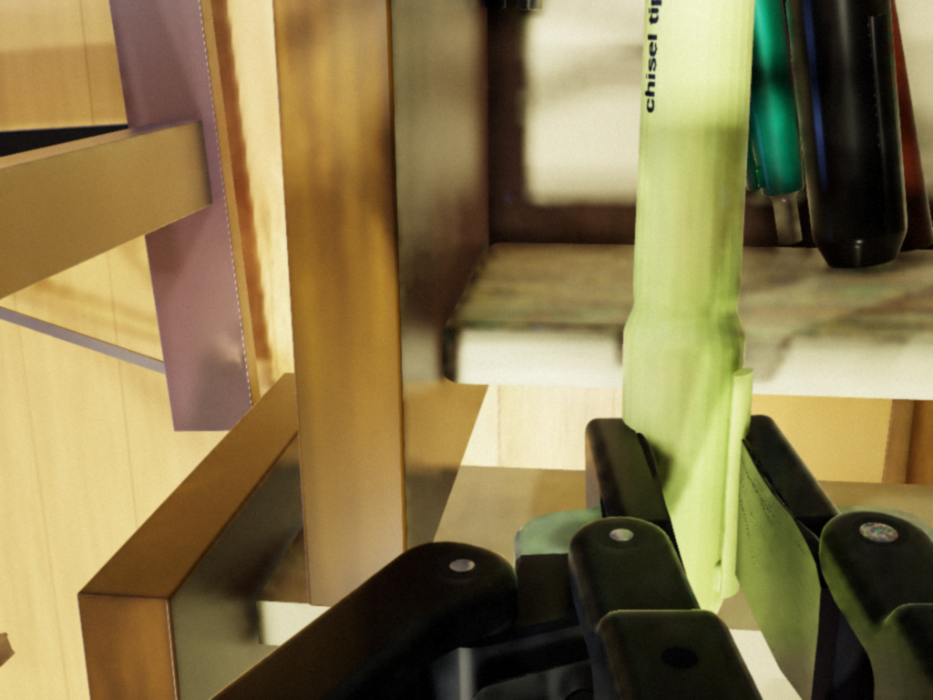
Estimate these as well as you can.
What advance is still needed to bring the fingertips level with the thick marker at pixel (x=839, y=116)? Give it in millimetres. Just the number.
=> 67
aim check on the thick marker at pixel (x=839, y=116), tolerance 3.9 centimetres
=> no
